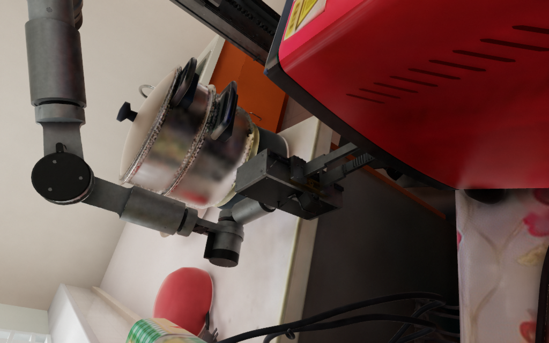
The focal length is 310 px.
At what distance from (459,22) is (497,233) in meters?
0.303

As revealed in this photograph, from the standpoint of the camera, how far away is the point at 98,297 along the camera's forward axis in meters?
1.631

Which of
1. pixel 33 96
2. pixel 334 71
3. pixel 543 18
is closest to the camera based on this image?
pixel 543 18

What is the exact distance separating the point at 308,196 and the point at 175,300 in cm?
48.4

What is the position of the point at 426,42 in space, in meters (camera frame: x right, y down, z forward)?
(0.089, -0.075, 0.180)

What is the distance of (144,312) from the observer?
1127 millimetres

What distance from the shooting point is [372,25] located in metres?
0.186

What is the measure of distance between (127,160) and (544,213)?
2.155 ft

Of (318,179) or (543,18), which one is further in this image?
(318,179)

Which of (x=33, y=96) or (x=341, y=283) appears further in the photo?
(x=341, y=283)

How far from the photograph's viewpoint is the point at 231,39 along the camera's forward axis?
1.008 meters

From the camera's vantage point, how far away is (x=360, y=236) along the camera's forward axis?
0.780 m

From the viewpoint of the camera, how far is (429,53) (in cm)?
18.6

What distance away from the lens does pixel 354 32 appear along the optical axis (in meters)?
0.196

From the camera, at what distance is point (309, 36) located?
222 mm

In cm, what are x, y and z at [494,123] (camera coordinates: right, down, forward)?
(15.7, -3.4, 22.2)

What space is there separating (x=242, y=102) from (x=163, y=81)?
163.5cm
